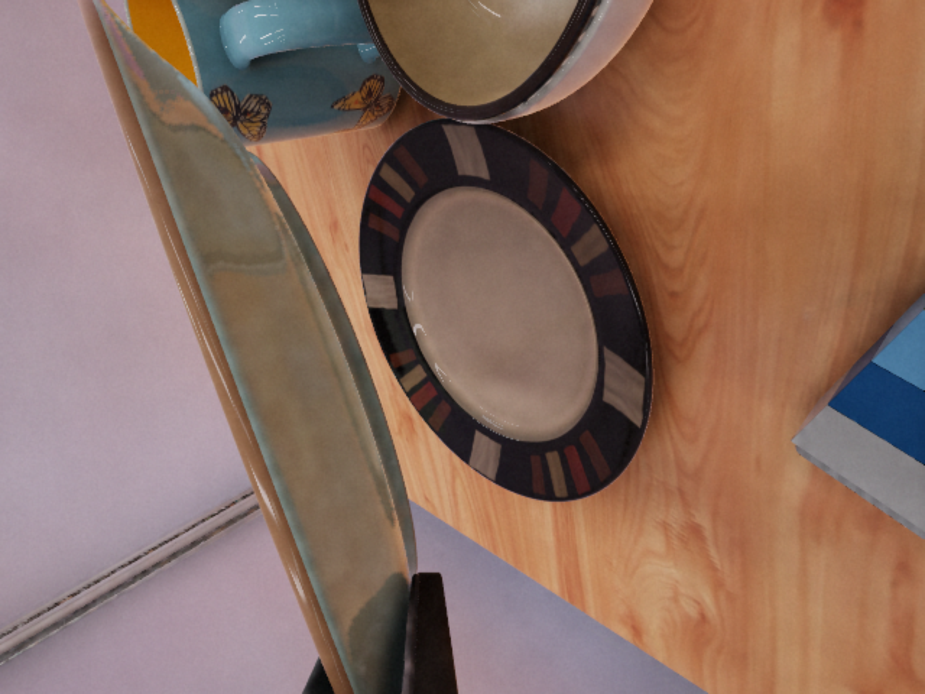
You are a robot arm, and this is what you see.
Looking through the wrist camera, do I go up or down to face the white bowl @ <610, 29> head-on?
[a] down [b] up
b

how far do the fingers have to go forward to get to the black-rimmed plate @ <484, 268>
[a] 9.6 cm [b] 20.9 cm
b

To center the black-rimmed plate @ <484, 268> on the gripper's axis, what sideways and vertical motion is required?
[a] 2.5 cm to the left, 2.9 cm down [b] 2.5 cm to the right, 2.9 cm up [c] 2.5 cm to the right, 2.9 cm down [d] 2.5 cm to the left, 2.9 cm up
b

You're trying to reach the white bowl @ <610, 29>. Move left or right?
[a] right [b] left
a

Distance the end effector must still advance to draw even with the white bowl @ <610, 29>?
[a] 2.2 cm [b] 1.1 cm [c] 4.2 cm [d] 8.3 cm
d

